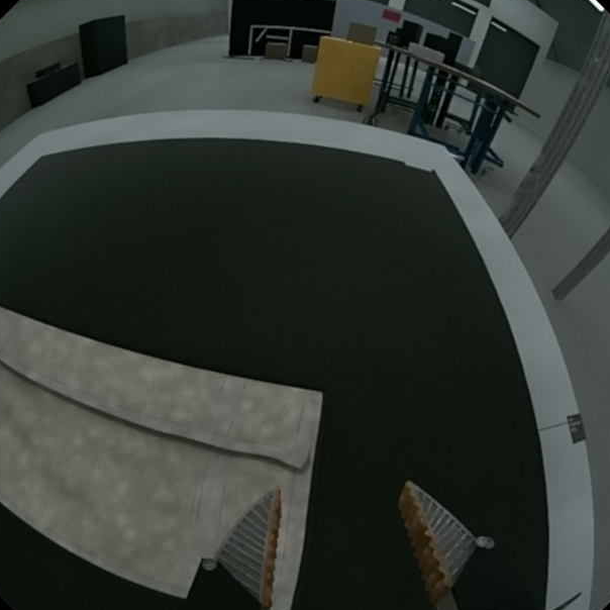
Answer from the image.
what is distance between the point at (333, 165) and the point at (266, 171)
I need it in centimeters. 13.0 centimeters
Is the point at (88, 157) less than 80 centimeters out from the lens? yep
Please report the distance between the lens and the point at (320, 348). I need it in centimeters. 27.8 centimeters
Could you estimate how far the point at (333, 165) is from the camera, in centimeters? 49.4 centimeters
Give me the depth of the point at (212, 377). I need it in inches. 9.3 inches
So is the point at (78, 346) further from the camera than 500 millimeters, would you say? nope
